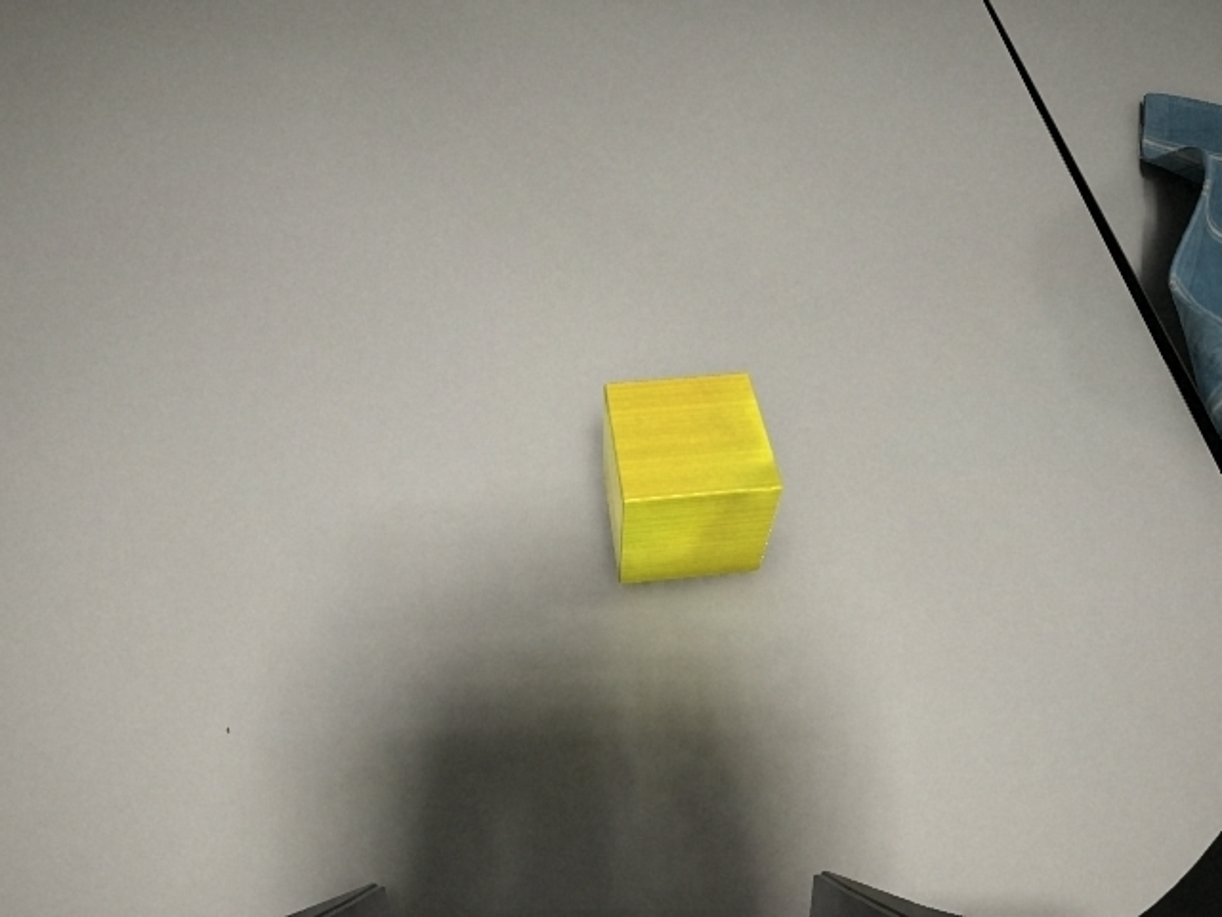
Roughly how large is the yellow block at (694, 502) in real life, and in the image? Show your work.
True size ≈ 6.9 cm
Opposite edges: (683, 378), (702, 576)
Size in pixels = √((702 − 683)² + (576 − 378)²) = 199 px
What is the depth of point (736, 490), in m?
0.260
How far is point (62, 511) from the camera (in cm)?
31.3
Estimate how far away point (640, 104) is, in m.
0.497
